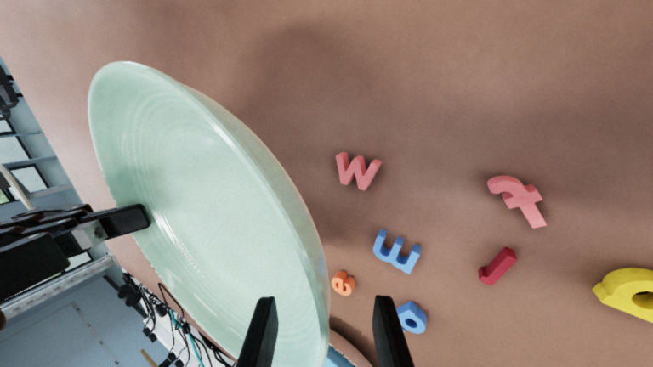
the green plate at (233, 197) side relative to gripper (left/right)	left
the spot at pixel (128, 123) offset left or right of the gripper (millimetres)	left: 128
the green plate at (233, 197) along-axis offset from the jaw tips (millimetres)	48
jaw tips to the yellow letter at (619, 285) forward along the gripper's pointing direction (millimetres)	22
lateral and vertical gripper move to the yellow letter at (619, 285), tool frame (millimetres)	right: 164; down: 14
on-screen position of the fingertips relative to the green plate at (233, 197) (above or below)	below
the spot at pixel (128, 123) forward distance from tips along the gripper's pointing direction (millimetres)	78
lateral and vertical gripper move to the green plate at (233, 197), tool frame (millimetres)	left: 54; up: 28
